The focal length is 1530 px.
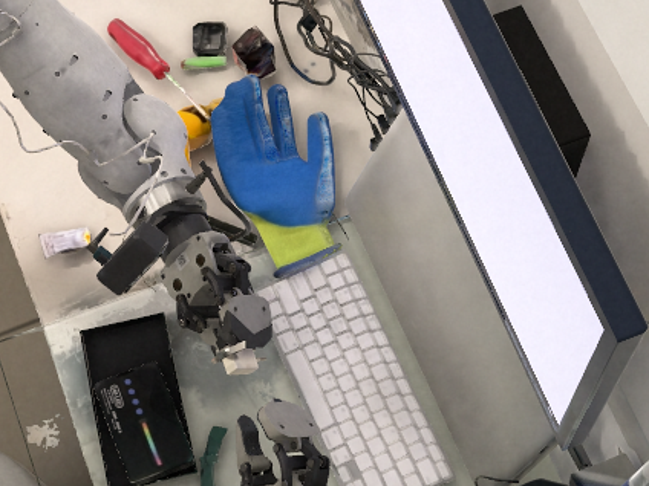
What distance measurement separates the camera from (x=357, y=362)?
165.2 centimetres

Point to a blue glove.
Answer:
(297, 233)

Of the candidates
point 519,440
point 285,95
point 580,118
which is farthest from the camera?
point 285,95

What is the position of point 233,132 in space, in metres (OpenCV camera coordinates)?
(-0.104, -0.126, 1.739)

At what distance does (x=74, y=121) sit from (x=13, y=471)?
0.86m

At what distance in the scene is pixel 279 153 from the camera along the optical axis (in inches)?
69.27

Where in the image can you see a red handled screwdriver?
(141,51)

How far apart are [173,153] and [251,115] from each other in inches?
10.43

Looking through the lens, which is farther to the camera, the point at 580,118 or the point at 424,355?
the point at 424,355

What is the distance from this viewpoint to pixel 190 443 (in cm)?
161.3

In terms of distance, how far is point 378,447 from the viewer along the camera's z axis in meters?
1.61

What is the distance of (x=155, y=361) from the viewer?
65.49 inches

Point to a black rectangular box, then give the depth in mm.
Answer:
(155, 443), 1606 mm

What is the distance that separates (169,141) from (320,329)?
0.30m

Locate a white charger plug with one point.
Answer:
(233, 356)

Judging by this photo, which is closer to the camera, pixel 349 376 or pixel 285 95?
pixel 349 376

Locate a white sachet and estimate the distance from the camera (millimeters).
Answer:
(78, 236), 1722 millimeters

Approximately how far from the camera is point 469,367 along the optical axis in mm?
1565

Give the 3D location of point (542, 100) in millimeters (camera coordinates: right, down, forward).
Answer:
(171, -112, 1206)

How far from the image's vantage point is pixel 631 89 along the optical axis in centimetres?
108.9

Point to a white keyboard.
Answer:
[317, 312]

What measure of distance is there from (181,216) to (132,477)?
299 millimetres

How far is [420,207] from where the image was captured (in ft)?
5.22
